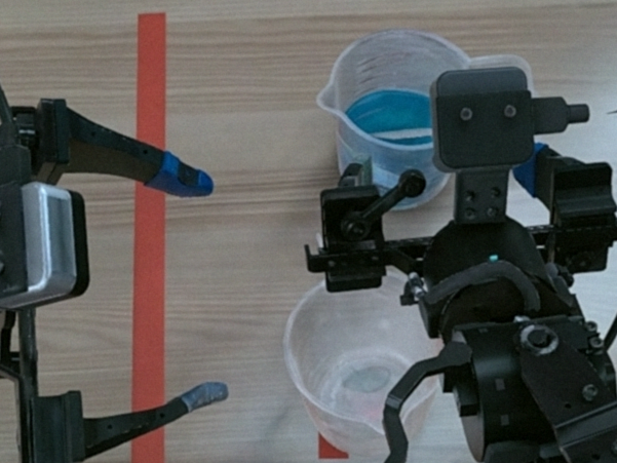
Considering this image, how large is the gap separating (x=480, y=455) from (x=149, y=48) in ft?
1.558

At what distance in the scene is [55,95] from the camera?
0.883 meters

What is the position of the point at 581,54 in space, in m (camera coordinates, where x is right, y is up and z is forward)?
(0.193, 0.125, 0.898)

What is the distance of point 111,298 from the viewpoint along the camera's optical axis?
80.9cm

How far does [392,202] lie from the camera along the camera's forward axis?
0.614m

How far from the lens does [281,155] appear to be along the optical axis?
2.821 ft

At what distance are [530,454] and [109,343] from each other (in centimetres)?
35.2

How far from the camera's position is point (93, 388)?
78.0 centimetres

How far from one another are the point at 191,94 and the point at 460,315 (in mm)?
373

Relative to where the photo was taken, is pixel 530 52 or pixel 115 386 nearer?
pixel 115 386

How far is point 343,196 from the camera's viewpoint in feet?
2.043

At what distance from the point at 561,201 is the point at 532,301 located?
9.3cm

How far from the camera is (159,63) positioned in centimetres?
89.6

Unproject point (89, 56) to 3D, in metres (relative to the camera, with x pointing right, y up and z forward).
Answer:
(-0.155, 0.124, 0.899)

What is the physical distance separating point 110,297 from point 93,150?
0.257 metres

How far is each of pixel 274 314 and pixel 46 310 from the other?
0.146 metres

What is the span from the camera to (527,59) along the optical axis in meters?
0.897

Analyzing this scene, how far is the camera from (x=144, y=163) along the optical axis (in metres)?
0.579

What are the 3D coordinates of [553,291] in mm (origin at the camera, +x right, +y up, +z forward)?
(112, -27, 577)
